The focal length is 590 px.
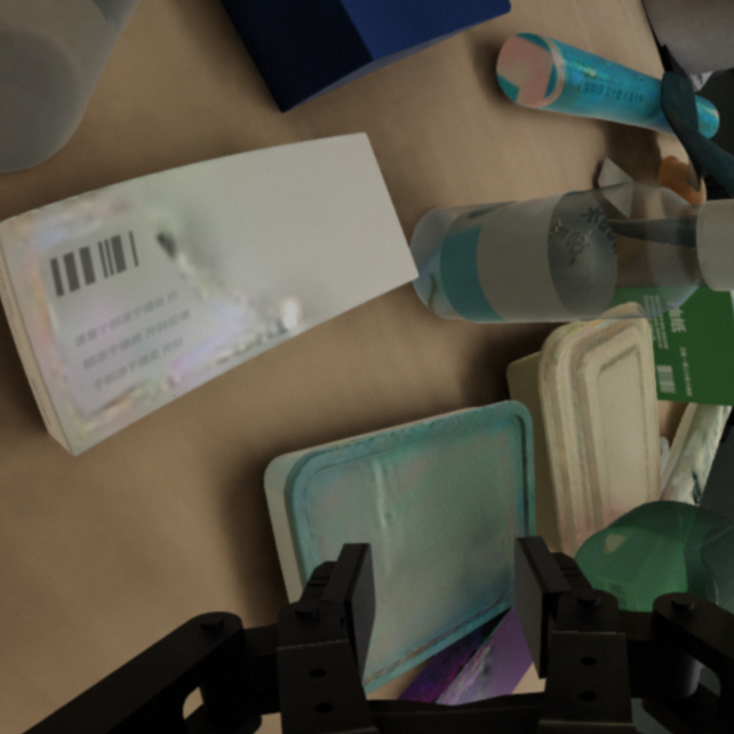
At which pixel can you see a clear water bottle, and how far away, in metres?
[575,231], 0.201 metres

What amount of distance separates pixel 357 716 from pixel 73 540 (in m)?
0.162

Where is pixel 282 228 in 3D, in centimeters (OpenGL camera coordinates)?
(-2.6, 4.3, -17.8)

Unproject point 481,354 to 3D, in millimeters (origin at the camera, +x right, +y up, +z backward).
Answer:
(63, 7, -319)

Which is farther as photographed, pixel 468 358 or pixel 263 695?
pixel 468 358

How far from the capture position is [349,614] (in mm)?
115

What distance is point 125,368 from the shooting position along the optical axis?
0.149m

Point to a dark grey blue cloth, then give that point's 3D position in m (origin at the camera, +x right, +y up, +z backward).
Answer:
(676, 94), at (0.227, 0.217, -0.373)

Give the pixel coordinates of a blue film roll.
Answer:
(528, 66)

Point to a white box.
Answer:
(174, 246)

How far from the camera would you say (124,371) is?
149 millimetres

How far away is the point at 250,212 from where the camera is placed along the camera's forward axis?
171mm

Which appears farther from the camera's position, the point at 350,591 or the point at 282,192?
the point at 282,192

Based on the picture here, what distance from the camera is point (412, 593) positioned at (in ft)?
0.811

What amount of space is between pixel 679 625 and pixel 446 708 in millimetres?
46

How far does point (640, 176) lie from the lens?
438 millimetres

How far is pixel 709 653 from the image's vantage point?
0.078 meters

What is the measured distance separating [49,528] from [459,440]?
177 millimetres

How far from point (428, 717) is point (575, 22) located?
46.2cm

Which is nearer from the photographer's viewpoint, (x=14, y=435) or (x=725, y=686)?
(x=725, y=686)

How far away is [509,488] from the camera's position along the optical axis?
28.7 centimetres
